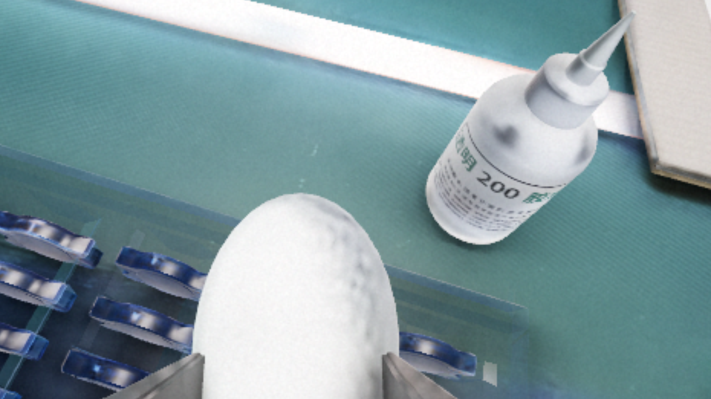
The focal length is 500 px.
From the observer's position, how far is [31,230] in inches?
8.10

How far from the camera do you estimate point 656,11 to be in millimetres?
402

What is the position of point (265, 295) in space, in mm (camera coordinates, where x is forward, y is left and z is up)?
(109, 20, -19)

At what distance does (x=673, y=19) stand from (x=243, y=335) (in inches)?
17.24

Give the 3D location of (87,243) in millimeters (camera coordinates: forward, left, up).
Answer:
(215, 118, -18)

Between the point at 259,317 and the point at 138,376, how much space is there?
0.379 ft

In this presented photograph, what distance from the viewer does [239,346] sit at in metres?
0.10

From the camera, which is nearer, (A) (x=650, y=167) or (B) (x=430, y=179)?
(B) (x=430, y=179)

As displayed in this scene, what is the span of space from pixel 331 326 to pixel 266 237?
0.94 inches

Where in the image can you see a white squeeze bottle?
(511, 141)

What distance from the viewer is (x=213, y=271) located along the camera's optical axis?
0.11m

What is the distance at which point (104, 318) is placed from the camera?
20.4 cm

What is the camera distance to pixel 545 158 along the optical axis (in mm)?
208

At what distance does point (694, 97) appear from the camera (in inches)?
14.30

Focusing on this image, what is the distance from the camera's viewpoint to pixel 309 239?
115 mm

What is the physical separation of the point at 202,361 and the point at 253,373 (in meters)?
0.01
